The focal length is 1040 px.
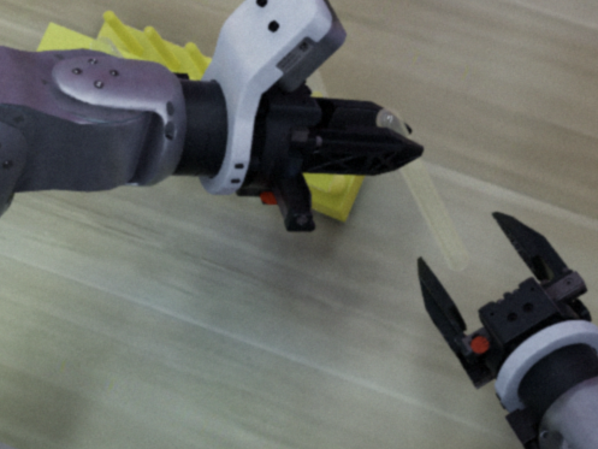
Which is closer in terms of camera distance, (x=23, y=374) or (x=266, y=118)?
(x=266, y=118)

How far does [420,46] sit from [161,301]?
0.275 metres

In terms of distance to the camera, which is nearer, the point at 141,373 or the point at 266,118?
the point at 266,118

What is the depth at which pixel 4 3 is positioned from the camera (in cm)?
83.6

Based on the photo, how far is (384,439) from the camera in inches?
29.10

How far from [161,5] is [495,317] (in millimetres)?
404

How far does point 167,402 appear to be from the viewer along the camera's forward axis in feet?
2.505

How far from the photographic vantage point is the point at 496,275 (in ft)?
2.458

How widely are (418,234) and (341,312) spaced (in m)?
0.081

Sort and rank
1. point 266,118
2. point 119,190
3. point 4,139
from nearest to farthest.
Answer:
point 4,139, point 266,118, point 119,190

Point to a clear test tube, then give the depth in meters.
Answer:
(437, 224), 0.620 meters

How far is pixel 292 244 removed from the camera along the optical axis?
0.772 meters

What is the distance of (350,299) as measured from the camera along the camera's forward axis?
0.760m

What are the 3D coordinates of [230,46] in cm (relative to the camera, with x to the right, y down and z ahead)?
(-3.3, -8.6, 50.1)

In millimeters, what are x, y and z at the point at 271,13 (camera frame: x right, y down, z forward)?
(-13, -99, 487)

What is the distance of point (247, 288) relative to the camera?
0.771 metres

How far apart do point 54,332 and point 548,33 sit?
434 millimetres

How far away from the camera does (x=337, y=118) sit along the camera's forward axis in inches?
21.99
